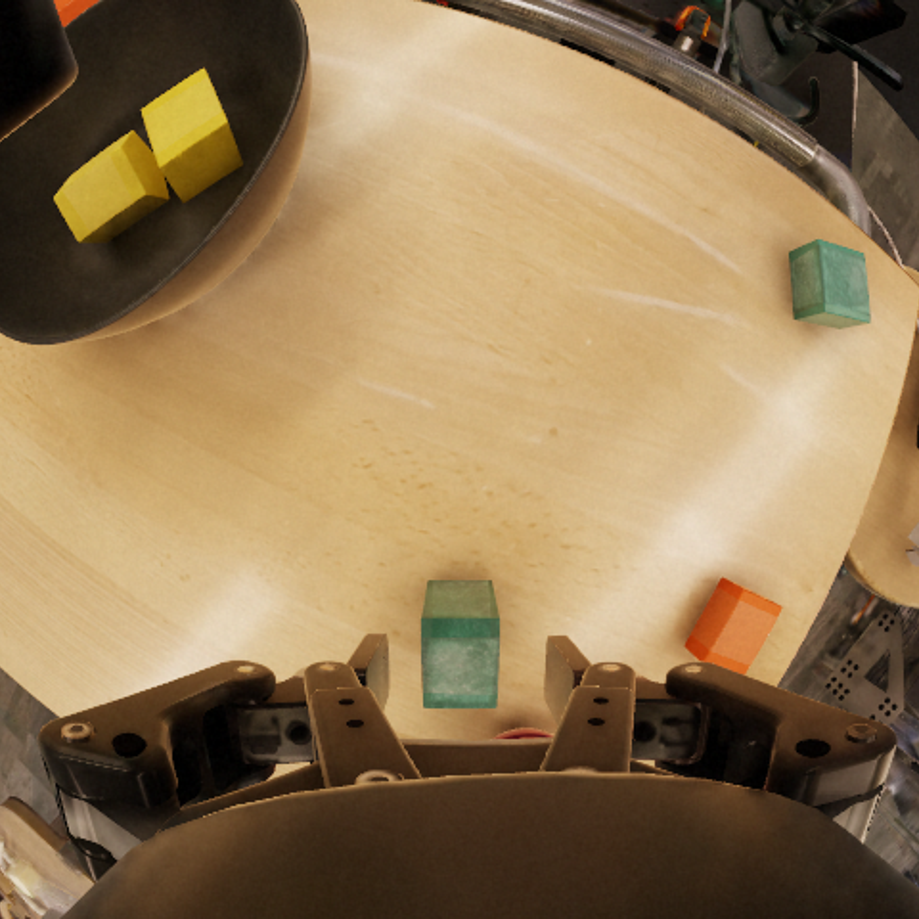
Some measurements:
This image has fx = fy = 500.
Q1. How wide do my fingers need to spread to hold the green block at x=468, y=632, in inches? Round it. Answer in JSON.
A1. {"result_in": 1}

